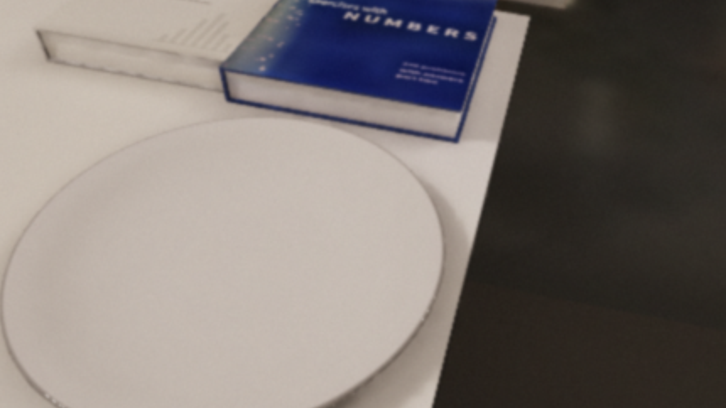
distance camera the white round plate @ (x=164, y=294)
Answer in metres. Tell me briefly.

The white round plate @ (x=164, y=294) sits about 0.460 metres away.

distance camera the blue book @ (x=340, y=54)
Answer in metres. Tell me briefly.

The blue book @ (x=340, y=54) sits about 0.609 metres away.

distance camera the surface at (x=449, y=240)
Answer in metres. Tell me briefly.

The surface at (x=449, y=240) sits about 0.491 metres away.

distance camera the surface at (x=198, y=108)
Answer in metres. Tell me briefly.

The surface at (x=198, y=108) sits about 0.614 metres away.

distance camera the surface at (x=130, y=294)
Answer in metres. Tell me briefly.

The surface at (x=130, y=294) sits about 0.461 metres away.

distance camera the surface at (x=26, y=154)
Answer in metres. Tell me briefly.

The surface at (x=26, y=154) sits about 0.574 metres away.

